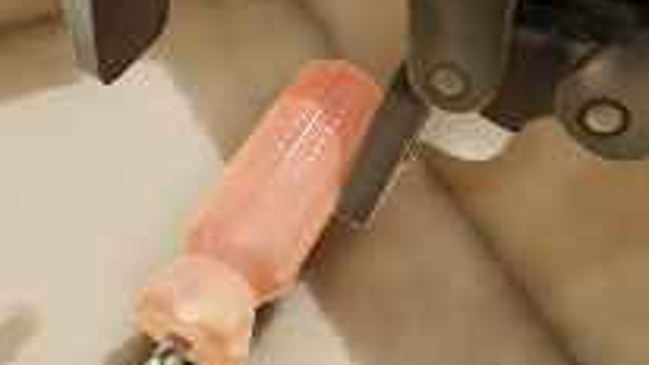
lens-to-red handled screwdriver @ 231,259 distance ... 15 cm.
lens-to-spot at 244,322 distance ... 15 cm.
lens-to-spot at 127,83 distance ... 20 cm.
